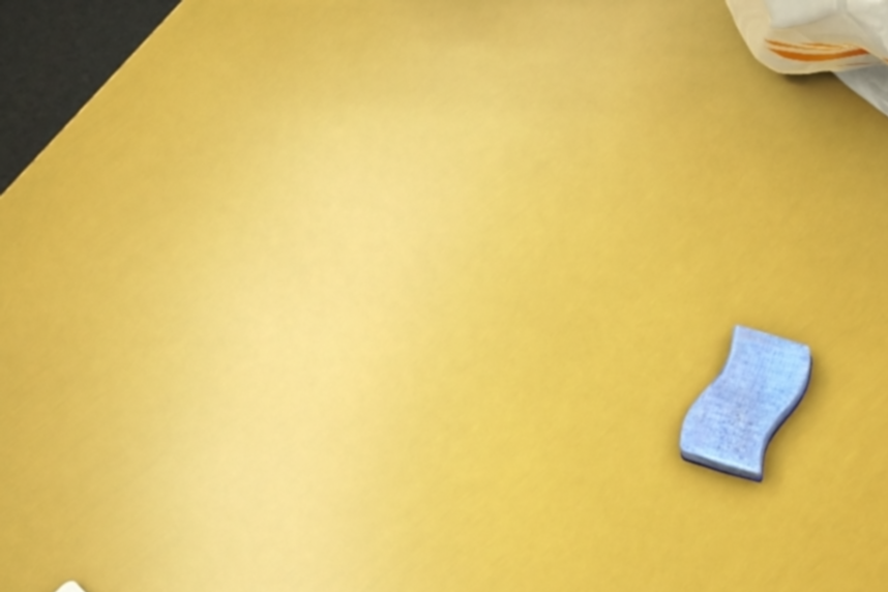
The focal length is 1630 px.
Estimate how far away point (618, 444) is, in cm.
124.1
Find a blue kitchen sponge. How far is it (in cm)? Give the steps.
Location: (738, 405)
Opposite edges: (713, 469), (778, 337)
Span in the image = √((778 − 713)² + (469 − 337)²) = 147 px
Actual span ≈ 11.3 cm
Depth = focal length × actual span / span in the image = 1630 × 11.3 / 147 = 125.3 cm
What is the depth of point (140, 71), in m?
1.48
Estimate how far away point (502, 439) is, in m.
1.26
